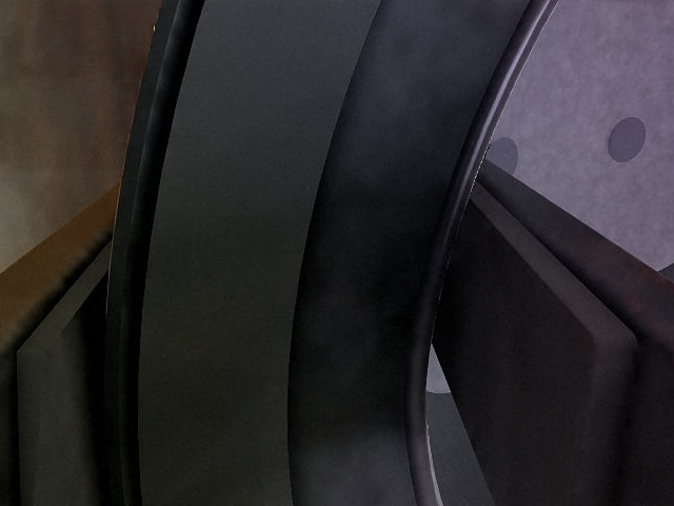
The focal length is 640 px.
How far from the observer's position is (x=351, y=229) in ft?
0.198

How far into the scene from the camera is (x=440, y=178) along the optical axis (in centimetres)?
6.3

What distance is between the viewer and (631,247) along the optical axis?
0.649 ft

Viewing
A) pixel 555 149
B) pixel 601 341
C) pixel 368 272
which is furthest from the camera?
pixel 555 149

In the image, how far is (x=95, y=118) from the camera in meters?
0.158

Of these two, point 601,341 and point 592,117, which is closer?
point 601,341

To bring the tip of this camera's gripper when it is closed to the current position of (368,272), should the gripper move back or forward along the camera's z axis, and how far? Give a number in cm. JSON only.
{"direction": "back", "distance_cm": 3.2}

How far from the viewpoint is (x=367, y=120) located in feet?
0.186

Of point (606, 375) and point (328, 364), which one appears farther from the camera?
point (328, 364)

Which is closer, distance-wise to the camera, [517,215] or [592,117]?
[517,215]

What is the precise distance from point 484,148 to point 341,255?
0.018 meters

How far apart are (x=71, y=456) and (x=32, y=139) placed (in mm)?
128

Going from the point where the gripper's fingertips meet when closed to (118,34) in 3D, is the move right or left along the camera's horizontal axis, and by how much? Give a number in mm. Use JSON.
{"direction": "left", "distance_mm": 50}

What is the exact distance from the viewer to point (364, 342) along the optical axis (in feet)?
0.219

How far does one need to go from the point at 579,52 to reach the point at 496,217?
0.396ft

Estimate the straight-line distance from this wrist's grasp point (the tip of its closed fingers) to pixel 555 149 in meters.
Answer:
0.108

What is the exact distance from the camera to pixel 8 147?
0.497 feet

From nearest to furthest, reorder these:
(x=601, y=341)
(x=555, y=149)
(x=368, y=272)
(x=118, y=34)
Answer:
(x=601, y=341)
(x=368, y=272)
(x=118, y=34)
(x=555, y=149)

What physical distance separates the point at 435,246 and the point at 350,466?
0.027 metres

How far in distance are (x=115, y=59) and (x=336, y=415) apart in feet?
0.401

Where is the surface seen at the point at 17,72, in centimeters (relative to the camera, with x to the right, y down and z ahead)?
(-7.5, -4.2, 14.7)

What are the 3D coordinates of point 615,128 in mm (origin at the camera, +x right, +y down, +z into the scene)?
(79, -36, 184)

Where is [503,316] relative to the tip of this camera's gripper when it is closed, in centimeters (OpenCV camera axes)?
(2.0, 0.5, -3.3)

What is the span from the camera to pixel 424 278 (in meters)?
0.067

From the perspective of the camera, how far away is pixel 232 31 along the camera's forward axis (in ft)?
0.143

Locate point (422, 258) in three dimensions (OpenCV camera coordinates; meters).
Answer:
(0.009, 0.001, 0.066)
